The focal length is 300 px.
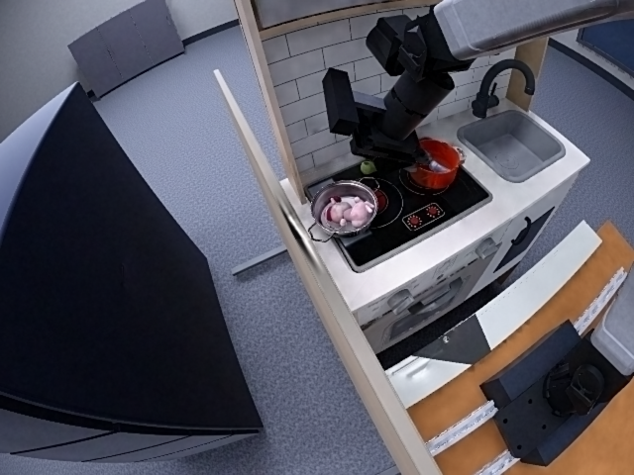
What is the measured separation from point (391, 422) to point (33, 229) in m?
0.462

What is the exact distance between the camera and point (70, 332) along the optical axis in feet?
0.942

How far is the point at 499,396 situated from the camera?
295mm

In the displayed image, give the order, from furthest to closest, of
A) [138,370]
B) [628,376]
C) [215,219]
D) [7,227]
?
[215,219] → [138,370] → [7,227] → [628,376]

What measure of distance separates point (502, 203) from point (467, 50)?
314mm

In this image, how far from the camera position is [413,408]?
35.0 centimetres

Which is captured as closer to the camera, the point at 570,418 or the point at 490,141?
the point at 570,418

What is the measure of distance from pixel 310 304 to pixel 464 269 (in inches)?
26.15

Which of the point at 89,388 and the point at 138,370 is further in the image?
the point at 138,370

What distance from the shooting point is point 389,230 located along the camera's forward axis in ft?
1.421

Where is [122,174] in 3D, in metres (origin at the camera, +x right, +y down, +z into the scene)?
(-0.502, -0.162, 0.664)

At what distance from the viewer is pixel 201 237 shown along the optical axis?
1.330m

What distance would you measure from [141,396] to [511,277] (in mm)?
1194

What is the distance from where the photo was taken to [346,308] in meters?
0.233

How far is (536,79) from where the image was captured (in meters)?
0.485

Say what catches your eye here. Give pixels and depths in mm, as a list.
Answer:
- oven knob (398, 298): 420 mm

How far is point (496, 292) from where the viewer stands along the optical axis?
0.974 m

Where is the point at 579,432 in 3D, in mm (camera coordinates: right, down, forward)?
(323, 241, 218)
